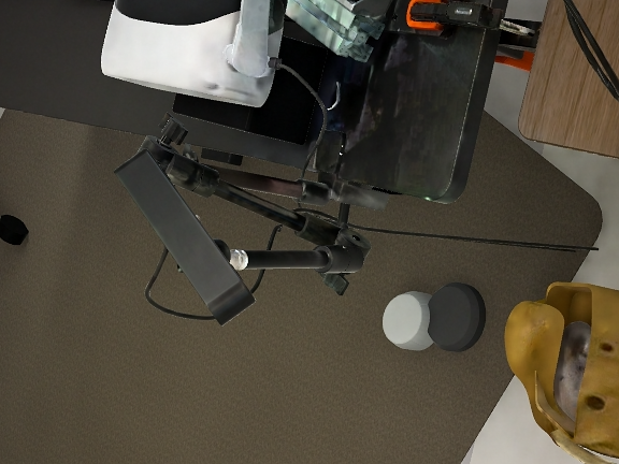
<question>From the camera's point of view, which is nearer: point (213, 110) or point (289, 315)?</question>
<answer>Point (213, 110).</answer>
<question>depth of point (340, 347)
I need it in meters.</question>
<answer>2.65m.</answer>
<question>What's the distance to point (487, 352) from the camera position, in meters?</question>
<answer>2.46m.</answer>
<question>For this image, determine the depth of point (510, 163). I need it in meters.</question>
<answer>2.48m.</answer>
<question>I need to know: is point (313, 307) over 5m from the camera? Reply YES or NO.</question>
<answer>NO.</answer>
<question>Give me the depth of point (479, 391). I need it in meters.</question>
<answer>2.46m.</answer>
